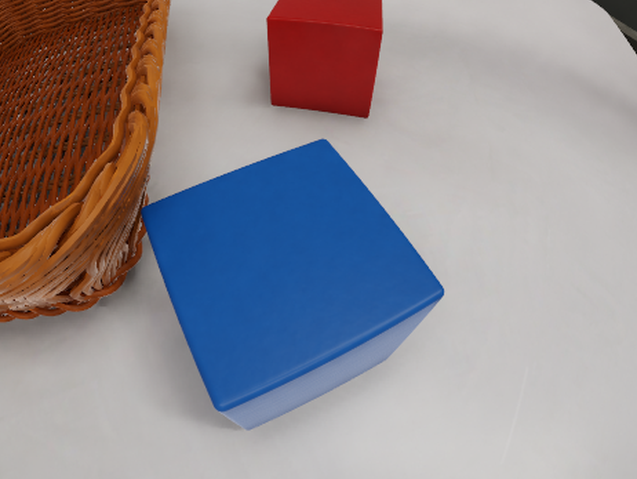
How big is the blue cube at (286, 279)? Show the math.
True size ≈ 4.8 cm
Endpoints: (180, 325), (401, 230)
Size in pixels = √((401 − 180)² + (325 − 230)²) = 241 px
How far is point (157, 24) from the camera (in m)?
0.103
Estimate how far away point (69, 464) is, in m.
0.094
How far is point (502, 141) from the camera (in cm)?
16.0
